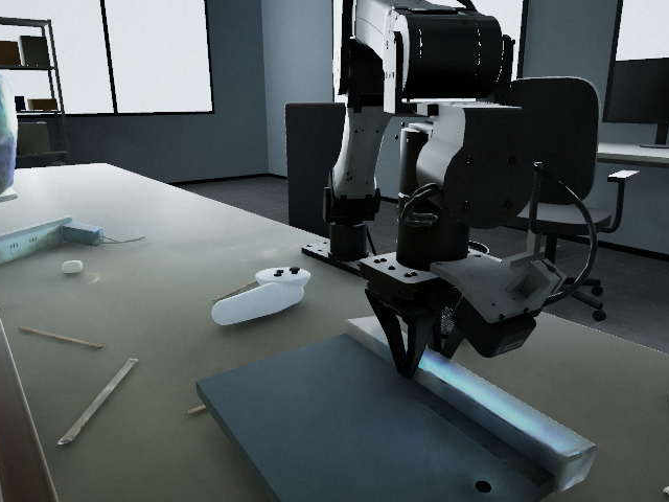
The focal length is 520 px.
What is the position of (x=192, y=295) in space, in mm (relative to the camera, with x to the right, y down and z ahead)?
(-204, 64, 751)

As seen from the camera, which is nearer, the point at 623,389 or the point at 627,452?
the point at 627,452

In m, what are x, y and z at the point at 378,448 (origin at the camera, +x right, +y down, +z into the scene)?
(0.030, 0.133, 0.352)

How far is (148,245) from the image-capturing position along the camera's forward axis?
3.333 ft

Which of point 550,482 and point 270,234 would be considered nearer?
point 550,482

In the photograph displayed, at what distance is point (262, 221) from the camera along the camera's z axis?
120.9cm

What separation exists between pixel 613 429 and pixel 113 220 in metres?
1.123

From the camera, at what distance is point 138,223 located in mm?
1201

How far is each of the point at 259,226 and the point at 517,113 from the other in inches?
35.61

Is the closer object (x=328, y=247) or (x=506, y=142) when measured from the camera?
(x=506, y=142)

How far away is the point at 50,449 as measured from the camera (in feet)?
1.382

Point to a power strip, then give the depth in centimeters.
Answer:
(67, 228), 101.7 centimeters

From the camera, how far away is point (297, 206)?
2.122 metres

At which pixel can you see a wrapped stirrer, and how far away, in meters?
(75,428), 0.443 meters

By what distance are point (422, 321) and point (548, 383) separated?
7.96 inches

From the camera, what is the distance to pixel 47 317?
680 mm

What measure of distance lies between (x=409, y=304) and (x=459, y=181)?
5.11 inches

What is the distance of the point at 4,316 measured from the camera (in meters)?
0.684

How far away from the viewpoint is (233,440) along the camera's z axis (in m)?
0.369
